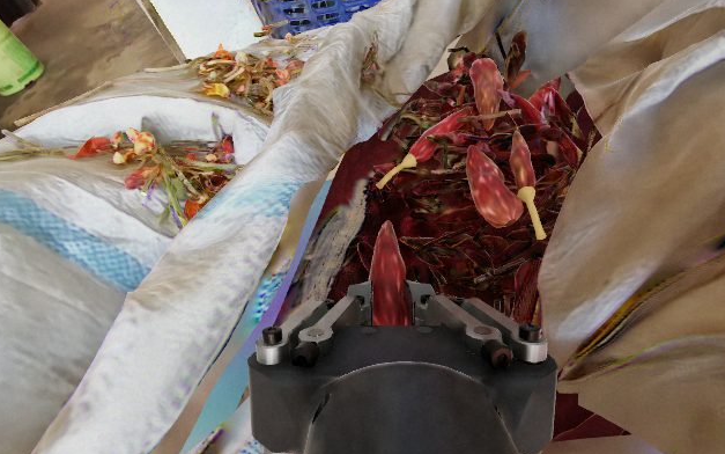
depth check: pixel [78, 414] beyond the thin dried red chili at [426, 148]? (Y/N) N
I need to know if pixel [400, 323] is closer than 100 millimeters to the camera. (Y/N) N
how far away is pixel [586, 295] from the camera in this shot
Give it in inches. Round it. 7 inches
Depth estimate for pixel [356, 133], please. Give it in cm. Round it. 26 centimeters
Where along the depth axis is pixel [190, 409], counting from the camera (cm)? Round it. 19 centimeters
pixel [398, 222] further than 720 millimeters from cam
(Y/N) N
